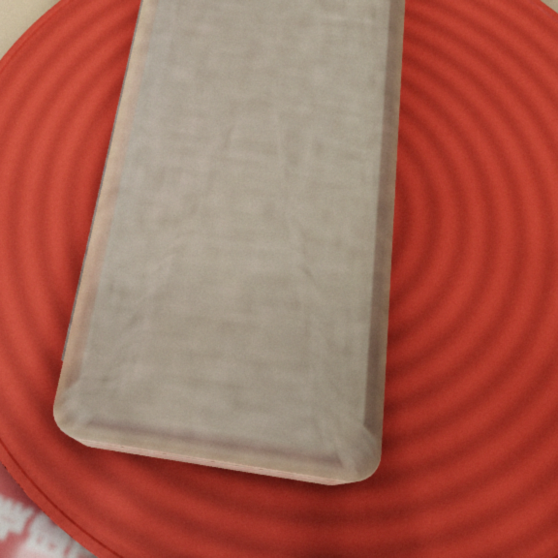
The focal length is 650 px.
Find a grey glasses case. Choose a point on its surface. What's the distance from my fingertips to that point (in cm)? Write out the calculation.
Where the fingertips would meet: at (229, 324), depth: about 8.7 cm
Grey glasses case: at (187, 275), depth: about 12.0 cm
Ahead = object depth - fingertip depth = 12.0 - 8.7 = 3.3 cm
Right of the fingertips: about -0.6 cm
Down from the fingertips: about -0.7 cm
Distance = sqrt(ahead^2 + right^2 + down^2) = sqrt(3.3^2 + (-0.6)^2 + (-0.7)^2) = 3.4 cm
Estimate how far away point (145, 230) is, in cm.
12.3
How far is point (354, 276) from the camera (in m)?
0.119
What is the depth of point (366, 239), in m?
0.122
